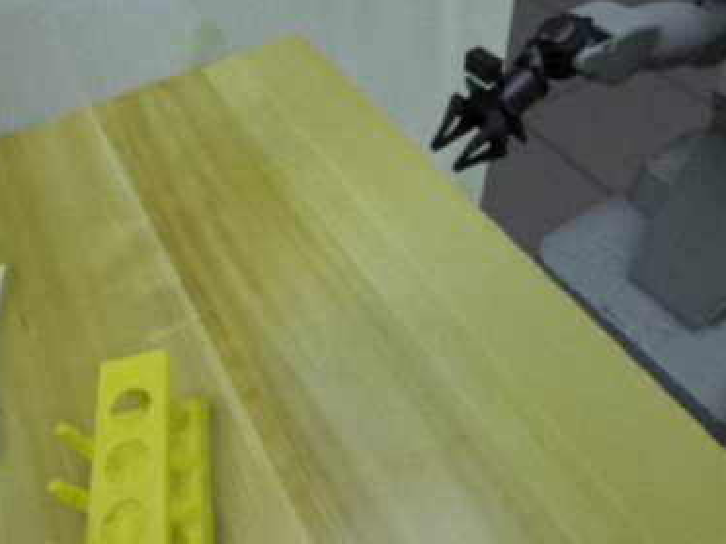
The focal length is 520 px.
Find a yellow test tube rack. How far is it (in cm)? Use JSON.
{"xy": [174, 453], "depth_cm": 36.6}
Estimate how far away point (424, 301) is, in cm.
44.9
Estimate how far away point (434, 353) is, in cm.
41.9
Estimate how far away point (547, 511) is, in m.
0.348
